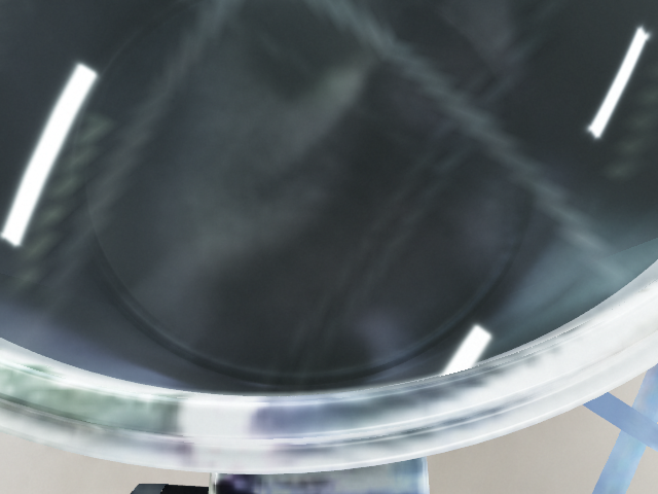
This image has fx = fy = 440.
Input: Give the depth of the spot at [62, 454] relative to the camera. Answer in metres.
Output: 0.168 metres.
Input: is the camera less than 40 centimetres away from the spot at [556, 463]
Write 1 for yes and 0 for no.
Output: 1
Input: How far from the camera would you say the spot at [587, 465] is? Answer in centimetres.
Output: It's 16.6 centimetres away.
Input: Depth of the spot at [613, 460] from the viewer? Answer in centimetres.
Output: 16.6 centimetres or so.
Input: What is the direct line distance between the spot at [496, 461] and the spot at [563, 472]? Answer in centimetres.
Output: Around 2.5 centimetres, point to point.
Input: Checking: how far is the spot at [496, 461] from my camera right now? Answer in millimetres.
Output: That's 167 millimetres.
